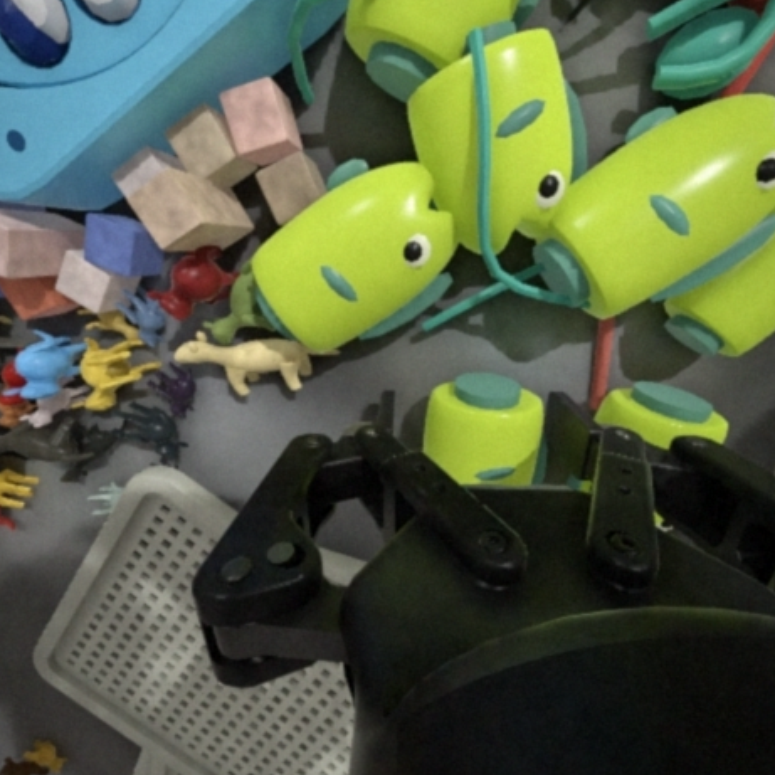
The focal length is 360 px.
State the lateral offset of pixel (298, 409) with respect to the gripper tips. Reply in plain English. Measured left/right from the fingertips, pixel (298, 409) sits 8.4 cm to the left.
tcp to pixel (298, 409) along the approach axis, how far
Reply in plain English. Ignoring sideways offset, pixel (298, 409) is ahead of the fingertips along the tool axis by 0.7 cm.
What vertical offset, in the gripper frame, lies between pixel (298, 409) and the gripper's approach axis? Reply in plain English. The vertical component of pixel (298, 409)'s offset from the gripper axis, in the wrist image, is 0.8 cm down.
